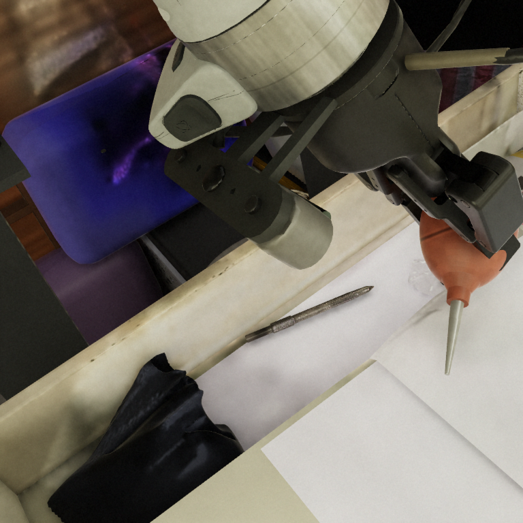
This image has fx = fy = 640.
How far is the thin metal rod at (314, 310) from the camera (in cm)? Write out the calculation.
Real size ≈ 14.9 cm
Opposite edges: (246, 339), (373, 286)
Size in the image = √((373 - 246)² + (339 - 286)²) = 138 px
Distance = focal length × real size / size in the image = 640 × 14.9 / 138 = 69.1 cm
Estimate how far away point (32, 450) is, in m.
0.60
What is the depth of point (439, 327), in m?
0.43
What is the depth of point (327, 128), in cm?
30.1
